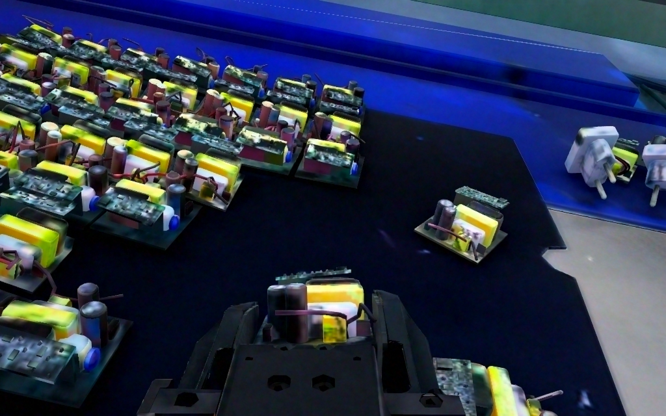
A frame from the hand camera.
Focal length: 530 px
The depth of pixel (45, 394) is 7.7in.
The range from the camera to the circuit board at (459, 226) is 12.6in.
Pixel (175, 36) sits 24.1in from the camera.
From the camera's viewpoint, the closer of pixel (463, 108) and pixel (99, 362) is pixel (99, 362).
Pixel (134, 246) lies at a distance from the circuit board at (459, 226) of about 7.3in.
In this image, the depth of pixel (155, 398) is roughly 5.2in.
